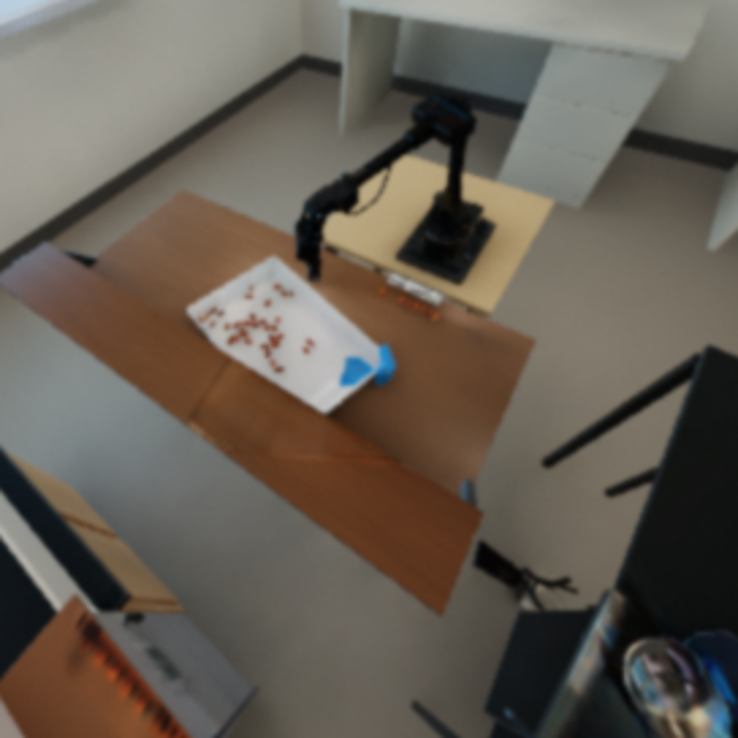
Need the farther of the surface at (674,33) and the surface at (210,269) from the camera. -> The surface at (674,33)
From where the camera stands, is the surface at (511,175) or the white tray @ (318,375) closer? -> The white tray @ (318,375)
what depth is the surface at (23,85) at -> 136.9 centimeters
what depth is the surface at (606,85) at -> 183.7 centimeters
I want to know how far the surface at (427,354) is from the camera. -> 85.7 centimeters
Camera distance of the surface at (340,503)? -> 57.8 centimeters
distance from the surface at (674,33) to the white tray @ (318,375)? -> 205.7 centimeters
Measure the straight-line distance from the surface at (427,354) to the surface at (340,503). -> 38.3 centimeters
